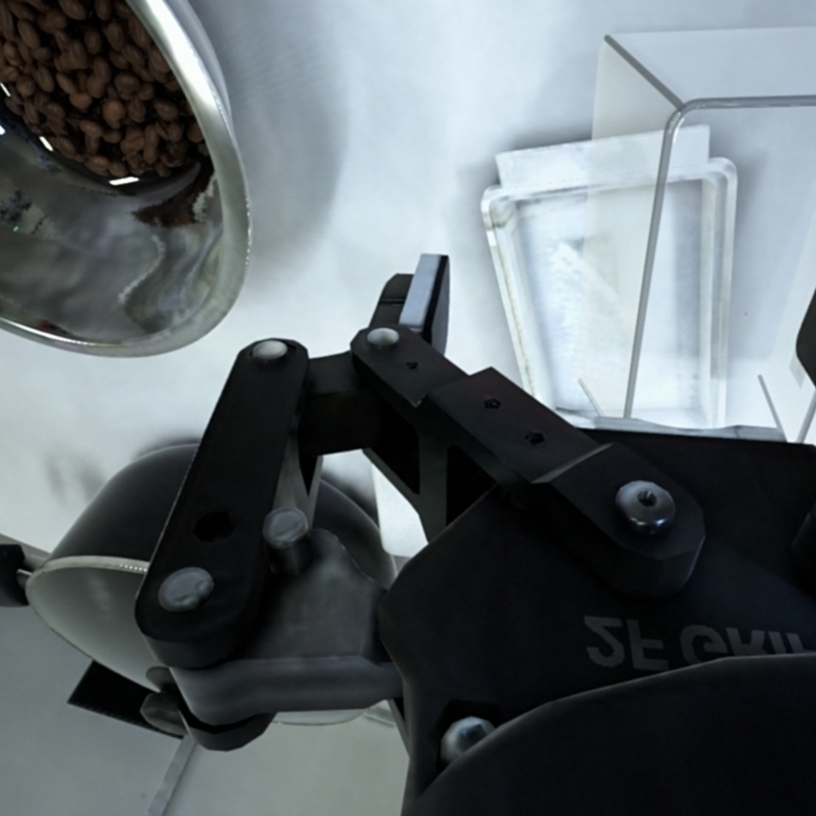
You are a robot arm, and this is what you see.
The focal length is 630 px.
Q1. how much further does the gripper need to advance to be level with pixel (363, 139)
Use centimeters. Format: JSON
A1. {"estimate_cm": 13}

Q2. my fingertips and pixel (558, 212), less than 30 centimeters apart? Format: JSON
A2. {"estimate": true}

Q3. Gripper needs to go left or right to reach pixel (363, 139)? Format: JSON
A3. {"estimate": "left"}

